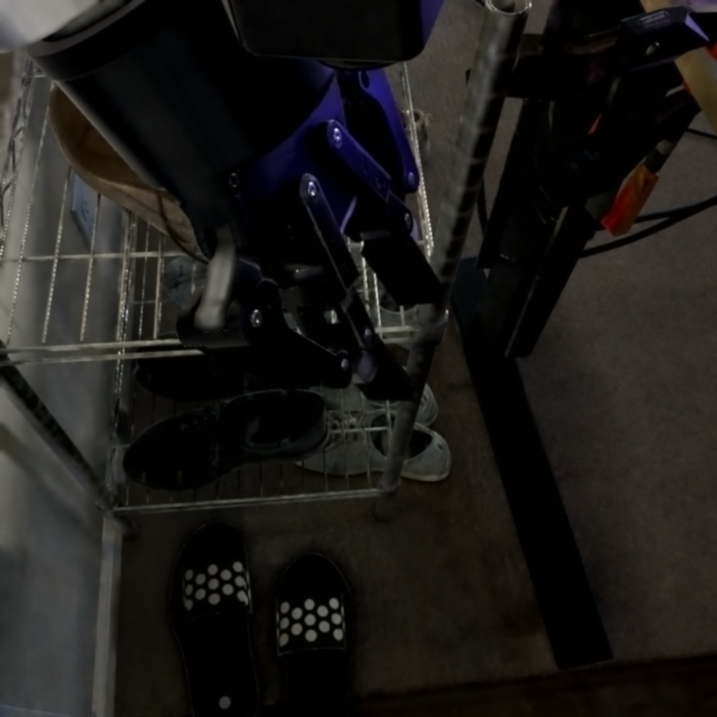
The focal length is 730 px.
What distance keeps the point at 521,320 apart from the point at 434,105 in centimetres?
106.6

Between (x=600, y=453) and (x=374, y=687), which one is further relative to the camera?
(x=600, y=453)

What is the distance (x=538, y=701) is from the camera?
40.28 inches

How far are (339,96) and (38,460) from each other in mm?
688

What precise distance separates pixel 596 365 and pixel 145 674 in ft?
2.867

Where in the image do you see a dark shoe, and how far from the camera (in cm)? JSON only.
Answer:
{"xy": [297, 419], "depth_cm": 101.1}

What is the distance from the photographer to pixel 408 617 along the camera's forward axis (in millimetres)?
1062

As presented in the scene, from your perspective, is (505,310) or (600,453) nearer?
(505,310)

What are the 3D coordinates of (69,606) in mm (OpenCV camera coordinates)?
(-348, 298, 878)

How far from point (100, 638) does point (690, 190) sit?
1350 millimetres

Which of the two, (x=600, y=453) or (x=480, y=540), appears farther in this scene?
(x=600, y=453)

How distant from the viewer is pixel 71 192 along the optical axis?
101.5cm

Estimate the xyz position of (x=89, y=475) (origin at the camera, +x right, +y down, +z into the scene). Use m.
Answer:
(-0.322, 0.140, 0.872)

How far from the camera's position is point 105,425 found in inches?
43.27

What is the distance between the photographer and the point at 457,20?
171.3 cm

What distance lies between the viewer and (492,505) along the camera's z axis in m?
1.149

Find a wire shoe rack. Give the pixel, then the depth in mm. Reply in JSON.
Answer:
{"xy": [475, 142], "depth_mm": 433}

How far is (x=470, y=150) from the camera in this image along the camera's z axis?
440mm

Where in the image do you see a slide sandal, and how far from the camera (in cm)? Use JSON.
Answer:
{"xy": [318, 657], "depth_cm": 101.4}

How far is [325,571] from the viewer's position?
3.514 ft
